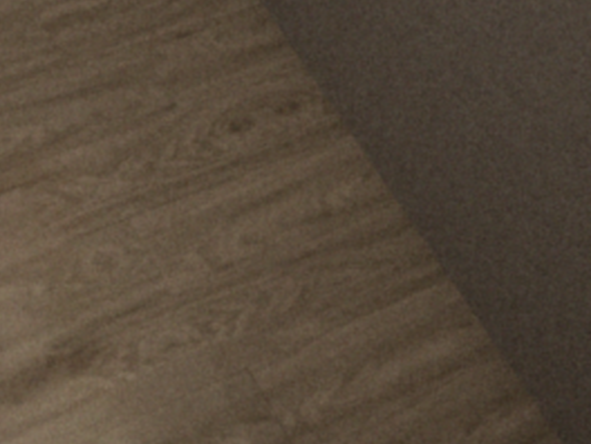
Query: Looking at this photo, what's the depth of the surface at <493, 312>? (Unit: feet)
Result: 7.3 feet
Query: Between the surface at <493, 312> and the surface at <381, 28>, how far is it? (Unit: feet)
Result: 1.6 feet
Query: Camera-to-surface at <381, 28> range? (Unit: feet)
Result: 7.3 feet
Query: Could you work out the distance between the surface at <254, 189> and the surface at <180, 104>? (Unit: feet)
Result: 0.6 feet
Query: How far does the surface at <475, 122> sit from the surface at <50, 241>? (Unit: feet)
Result: 2.2 feet
Query: What's the distance to the surface at <180, 104> from the camera position? (Unit: feet)
Result: 7.7 feet
Query: How far does the camera sit from the surface at <254, 189>? (Unit: feet)
Result: 7.6 feet
Query: depth from camera for the surface at <475, 122>
(Unit: feet)
Result: 6.9 feet
